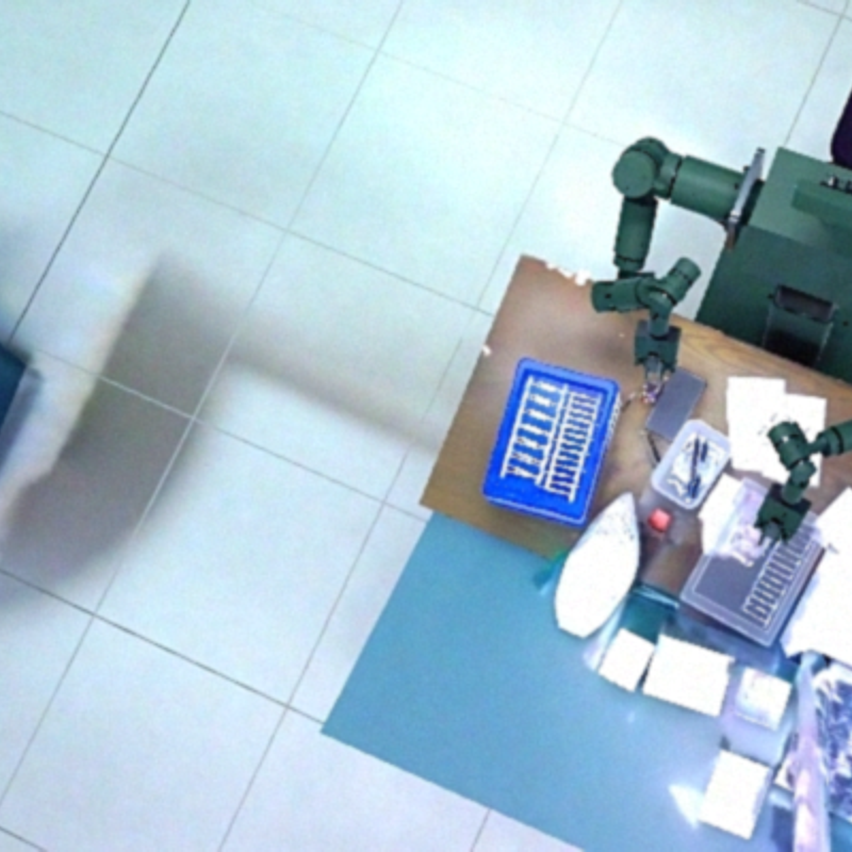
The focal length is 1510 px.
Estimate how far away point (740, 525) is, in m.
3.393
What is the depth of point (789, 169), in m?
2.985
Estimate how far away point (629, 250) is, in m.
3.238
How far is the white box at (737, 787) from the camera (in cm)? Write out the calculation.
True size ~ 15.1 cm
Opposite edges: (723, 828), (747, 760)
Size in pixels = sqrt((747 - 723)**2 + (828 - 760)**2) = 72 px
Depth = focal length * true size / size in pixels = 1510 * 15.1 / 72 = 316.7 cm
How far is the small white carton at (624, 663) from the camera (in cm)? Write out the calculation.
True size ~ 11.3 cm
Opposite edges: (615, 683), (638, 636)
Size in pixels = sqrt((638 - 615)**2 + (683 - 636)**2) = 52 px
Depth = focal length * true size / size in pixels = 1510 * 11.3 / 52 = 328.1 cm
